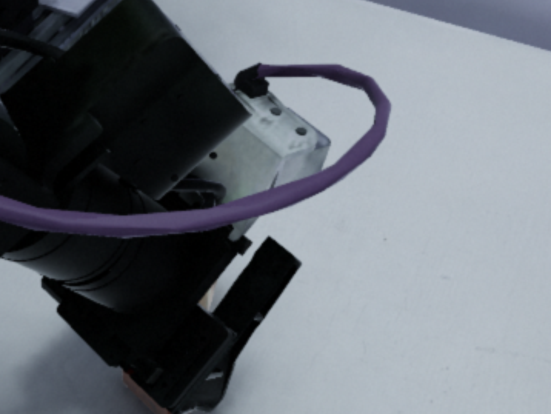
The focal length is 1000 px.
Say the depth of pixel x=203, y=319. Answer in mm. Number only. 509
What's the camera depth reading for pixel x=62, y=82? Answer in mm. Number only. 412
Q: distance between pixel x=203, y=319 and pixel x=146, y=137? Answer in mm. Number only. 128
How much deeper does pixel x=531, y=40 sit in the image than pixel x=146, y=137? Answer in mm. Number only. 557
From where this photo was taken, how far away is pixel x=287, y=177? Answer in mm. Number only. 510
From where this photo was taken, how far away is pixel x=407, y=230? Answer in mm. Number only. 735
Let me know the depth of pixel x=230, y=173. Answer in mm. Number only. 507
